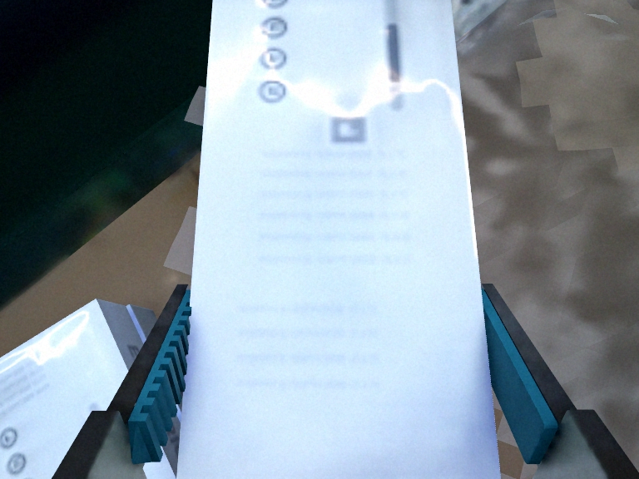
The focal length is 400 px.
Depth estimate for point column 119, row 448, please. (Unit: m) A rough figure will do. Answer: Estimated at 0.08 m.
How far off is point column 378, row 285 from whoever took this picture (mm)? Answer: I'd say 122 mm.
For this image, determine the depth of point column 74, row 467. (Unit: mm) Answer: Close to 75 mm.
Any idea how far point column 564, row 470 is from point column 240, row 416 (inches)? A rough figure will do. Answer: Looks like 3 in.
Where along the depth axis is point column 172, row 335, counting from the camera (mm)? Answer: Point column 172, row 335 sits about 111 mm away.
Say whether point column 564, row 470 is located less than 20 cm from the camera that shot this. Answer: yes
